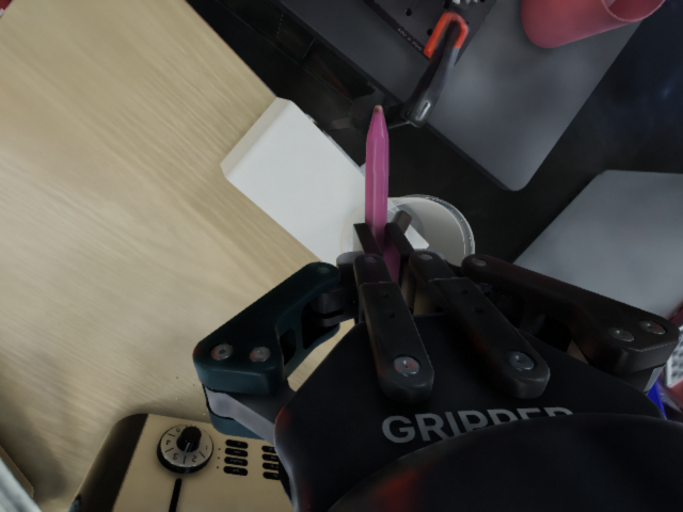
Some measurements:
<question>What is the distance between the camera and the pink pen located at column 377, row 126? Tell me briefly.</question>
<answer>It's about 149 mm away.</answer>
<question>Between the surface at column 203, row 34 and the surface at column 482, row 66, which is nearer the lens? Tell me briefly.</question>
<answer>It's the surface at column 203, row 34.</answer>
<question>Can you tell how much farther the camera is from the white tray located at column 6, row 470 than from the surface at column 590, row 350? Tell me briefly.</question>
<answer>Just about 194 mm.</answer>
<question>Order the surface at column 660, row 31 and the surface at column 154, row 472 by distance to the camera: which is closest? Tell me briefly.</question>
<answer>the surface at column 154, row 472</answer>
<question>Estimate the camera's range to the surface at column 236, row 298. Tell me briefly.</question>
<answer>The camera is 331 mm from the surface at column 236, row 298.</answer>
